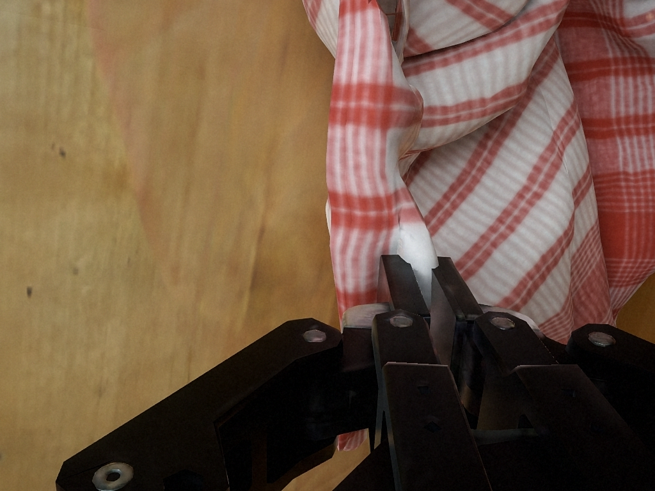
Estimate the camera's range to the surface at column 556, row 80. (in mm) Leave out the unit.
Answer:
274
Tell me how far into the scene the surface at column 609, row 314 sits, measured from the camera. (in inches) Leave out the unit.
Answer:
12.1
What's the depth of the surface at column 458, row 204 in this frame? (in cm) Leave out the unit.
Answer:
28.4
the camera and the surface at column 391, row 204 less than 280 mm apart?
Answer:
Yes
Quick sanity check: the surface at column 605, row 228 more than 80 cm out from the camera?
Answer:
No
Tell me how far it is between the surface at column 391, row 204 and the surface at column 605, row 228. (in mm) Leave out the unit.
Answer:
192
